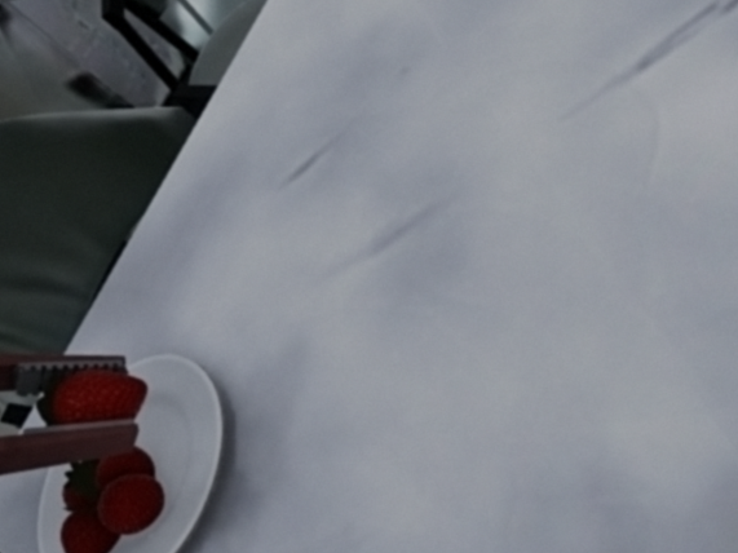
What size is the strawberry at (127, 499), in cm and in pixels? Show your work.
True size: about 3.5 cm
Edge pixels: (107, 485), (156, 519)
Size in the image = sqrt((156 - 107)^2 + (519 - 485)^2) = 60 px
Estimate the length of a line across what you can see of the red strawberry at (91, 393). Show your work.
True size: about 2.5 cm
Edge pixels: (91, 369), (91, 422)
Size in the image = 422 - 369 = 53 px
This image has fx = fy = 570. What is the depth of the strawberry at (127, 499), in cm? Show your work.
Distance = focal length * true size / size in the image = 570 * 3.5 / 60 = 33.2 cm
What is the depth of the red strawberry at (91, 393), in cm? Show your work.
Distance = focal length * true size / size in the image = 570 * 2.5 / 53 = 26.9 cm
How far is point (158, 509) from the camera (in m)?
0.34
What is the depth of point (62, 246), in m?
0.88
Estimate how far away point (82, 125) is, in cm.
83.4
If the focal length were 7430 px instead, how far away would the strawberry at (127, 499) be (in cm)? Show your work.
Distance = focal length * true size / size in the image = 7430 * 3.5 / 60 = 433.4 cm
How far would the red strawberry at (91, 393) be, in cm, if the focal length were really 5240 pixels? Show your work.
Distance = focal length * true size / size in the image = 5240 * 2.5 / 53 = 247.2 cm
